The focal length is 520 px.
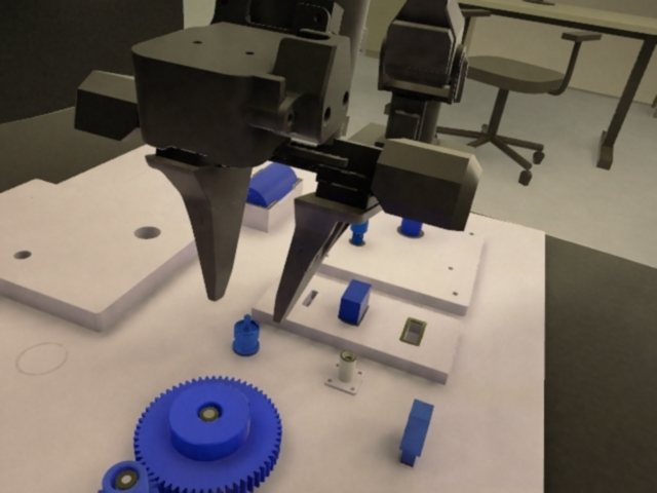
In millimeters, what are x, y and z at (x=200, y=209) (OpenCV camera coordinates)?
(-61, -18, 246)

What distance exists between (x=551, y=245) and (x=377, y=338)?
0.767 ft

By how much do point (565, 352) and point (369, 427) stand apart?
0.493 ft

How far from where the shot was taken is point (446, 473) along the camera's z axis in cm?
22.9

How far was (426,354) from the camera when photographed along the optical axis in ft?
0.924

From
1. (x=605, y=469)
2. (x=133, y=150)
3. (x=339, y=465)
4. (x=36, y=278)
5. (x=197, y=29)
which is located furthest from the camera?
(x=133, y=150)

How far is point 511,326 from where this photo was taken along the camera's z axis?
326 millimetres

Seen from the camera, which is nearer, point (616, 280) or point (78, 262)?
point (78, 262)

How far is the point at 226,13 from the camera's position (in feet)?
0.674

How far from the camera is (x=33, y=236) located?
1.077ft

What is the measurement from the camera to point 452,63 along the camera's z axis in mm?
517

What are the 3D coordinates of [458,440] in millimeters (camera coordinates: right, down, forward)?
(62, 92, 245)

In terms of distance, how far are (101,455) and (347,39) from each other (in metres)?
0.192

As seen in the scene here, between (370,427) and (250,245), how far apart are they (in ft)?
0.563

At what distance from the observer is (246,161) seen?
0.170 m

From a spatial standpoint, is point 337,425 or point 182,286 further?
point 182,286

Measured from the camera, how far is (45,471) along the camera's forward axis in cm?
20.9

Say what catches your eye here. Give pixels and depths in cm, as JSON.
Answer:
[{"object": "large blue gear", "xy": [169, 426], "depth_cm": 21.0}, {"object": "small blue stepped cylinder", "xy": [243, 334], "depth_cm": 27.0}, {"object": "small blue block", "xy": [422, 414], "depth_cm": 22.2}]
